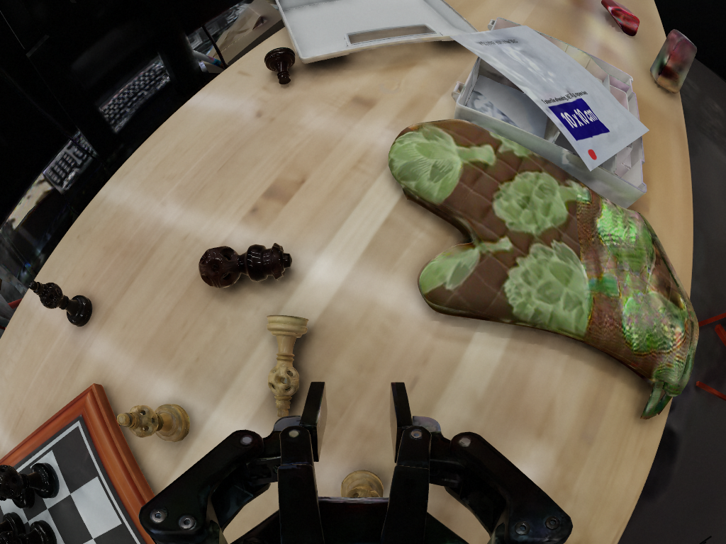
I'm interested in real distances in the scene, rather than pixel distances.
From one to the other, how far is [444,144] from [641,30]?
2.427 ft

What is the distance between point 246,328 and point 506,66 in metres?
0.327

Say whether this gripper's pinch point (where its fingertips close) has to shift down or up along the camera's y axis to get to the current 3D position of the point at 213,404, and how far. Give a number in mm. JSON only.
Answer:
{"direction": "down", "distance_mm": 33}

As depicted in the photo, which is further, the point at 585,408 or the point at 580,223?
the point at 580,223

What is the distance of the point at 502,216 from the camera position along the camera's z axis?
10.22 inches

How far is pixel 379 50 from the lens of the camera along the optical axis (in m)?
0.387

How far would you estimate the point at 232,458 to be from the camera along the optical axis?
11.1 cm

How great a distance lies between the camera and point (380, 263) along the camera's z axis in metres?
0.274

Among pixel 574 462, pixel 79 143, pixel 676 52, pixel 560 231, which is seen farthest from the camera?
pixel 79 143

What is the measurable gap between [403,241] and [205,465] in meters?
0.216

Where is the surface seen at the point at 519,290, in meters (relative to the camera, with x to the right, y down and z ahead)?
(0.111, 0.013, 0.238)

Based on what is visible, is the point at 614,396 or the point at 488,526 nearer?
the point at 488,526

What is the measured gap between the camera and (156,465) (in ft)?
0.689

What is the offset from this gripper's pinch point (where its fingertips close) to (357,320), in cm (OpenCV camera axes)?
(-0.1, -2.8, 8.2)

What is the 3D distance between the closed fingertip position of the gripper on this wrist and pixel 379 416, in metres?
0.067

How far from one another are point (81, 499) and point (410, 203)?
365mm

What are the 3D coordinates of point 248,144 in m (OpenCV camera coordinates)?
(-0.112, -0.125, 0.324)

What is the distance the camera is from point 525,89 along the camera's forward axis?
27.3 cm

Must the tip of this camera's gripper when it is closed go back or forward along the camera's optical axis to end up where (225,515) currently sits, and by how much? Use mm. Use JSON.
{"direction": "back", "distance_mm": 68}

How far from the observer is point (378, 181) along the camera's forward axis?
30.4 cm

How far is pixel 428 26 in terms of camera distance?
1.220ft

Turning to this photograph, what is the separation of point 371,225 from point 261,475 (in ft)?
0.681

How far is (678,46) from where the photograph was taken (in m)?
0.320

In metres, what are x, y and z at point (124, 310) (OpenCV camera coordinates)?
(-0.202, 0.033, 0.257)

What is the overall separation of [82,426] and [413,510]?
0.260 metres

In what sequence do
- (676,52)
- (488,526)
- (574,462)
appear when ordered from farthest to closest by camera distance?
(676,52) → (574,462) → (488,526)

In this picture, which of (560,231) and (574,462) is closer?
(574,462)
